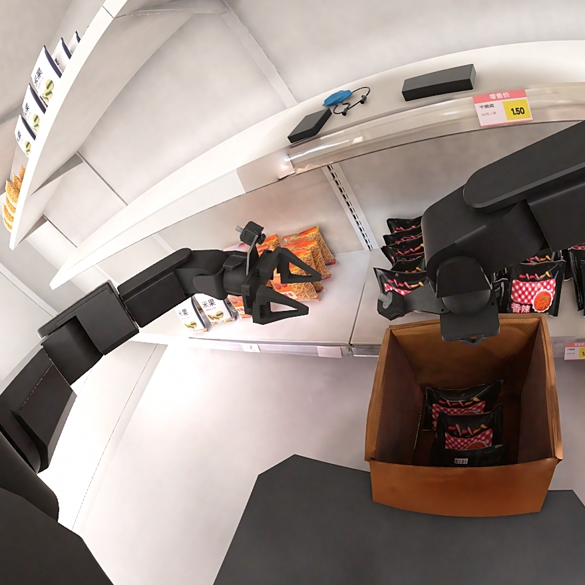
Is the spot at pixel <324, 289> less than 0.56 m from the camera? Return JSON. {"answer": false}
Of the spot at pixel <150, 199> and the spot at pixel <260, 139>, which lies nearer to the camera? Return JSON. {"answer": "spot at pixel <260, 139>"}
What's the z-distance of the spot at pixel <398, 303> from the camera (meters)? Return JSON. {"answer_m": 0.339}
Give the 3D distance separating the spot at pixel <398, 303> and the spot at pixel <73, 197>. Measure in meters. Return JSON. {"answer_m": 1.615}
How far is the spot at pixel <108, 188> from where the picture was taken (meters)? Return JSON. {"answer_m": 1.090}
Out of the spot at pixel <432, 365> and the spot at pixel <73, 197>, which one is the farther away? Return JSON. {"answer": "spot at pixel <73, 197>"}
